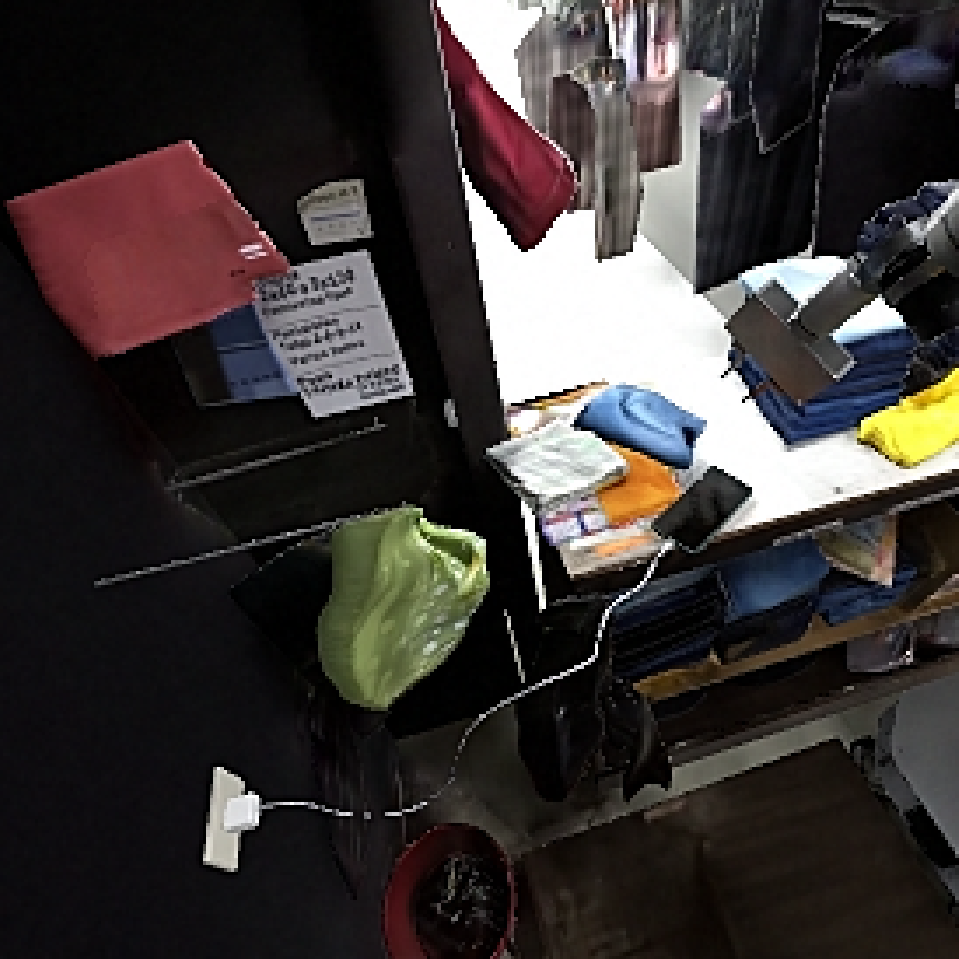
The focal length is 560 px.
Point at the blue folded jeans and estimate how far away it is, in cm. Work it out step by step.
Location: (617, 418)
Opposite edges: (592, 401), (696, 442)
Span in the image = √((696 − 592)² + (442 − 401)²) = 112 px
Physical span ≈ 18.4 cm
Depth = focal length × physical span ÷ span in the image = 560 × 18.4 ÷ 112 = 92.0 cm
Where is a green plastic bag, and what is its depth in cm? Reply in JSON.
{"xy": [414, 600], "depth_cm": 75.3}
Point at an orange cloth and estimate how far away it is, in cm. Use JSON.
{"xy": [628, 498], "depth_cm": 84.1}
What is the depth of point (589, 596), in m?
0.82
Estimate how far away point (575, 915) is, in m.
1.37
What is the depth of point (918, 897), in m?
1.34
